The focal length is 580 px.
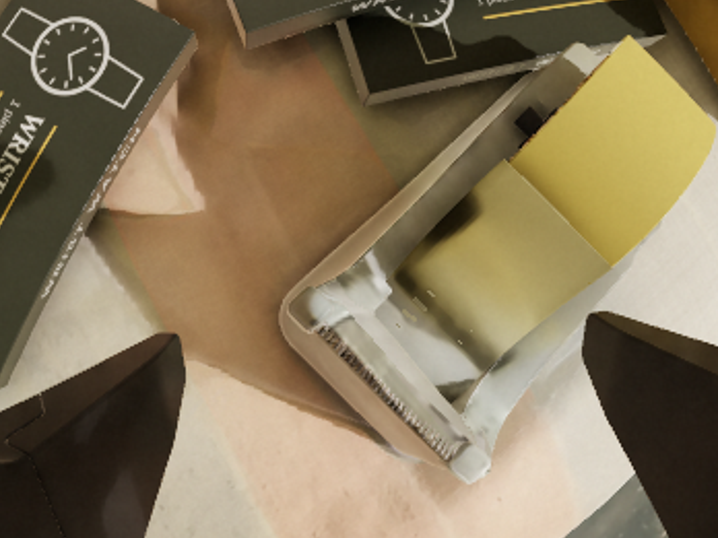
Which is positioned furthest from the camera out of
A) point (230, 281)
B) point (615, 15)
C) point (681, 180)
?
point (615, 15)

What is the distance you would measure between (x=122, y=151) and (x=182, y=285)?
6.9 centimetres

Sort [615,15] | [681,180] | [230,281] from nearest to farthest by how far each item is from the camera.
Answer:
[681,180] < [230,281] < [615,15]

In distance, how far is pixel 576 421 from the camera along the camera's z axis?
0.274m

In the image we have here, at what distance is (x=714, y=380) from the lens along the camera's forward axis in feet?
0.233

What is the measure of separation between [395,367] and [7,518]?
0.459ft

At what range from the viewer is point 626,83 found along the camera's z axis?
0.168 m

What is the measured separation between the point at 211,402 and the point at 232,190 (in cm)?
10.3

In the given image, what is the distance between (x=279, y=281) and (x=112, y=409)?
0.196 meters

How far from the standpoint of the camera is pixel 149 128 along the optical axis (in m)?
0.276

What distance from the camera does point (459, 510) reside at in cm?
26.3

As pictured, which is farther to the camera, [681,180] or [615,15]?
[615,15]

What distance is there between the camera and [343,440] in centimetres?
26.9

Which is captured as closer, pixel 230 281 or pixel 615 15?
pixel 230 281

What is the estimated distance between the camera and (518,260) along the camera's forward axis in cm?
18.9

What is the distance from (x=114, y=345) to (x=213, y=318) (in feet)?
0.167

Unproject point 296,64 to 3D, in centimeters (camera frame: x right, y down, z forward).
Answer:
(-3.3, -10.4, 28.4)

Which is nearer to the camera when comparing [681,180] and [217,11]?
[681,180]

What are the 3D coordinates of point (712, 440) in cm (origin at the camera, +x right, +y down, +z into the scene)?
(5.0, 2.6, 7.1)

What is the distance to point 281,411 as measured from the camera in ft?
0.879

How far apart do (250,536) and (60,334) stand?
0.434ft

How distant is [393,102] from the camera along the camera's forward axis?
28.8 centimetres

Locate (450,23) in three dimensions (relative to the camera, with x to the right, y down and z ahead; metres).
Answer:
(0.047, -0.123, 0.274)
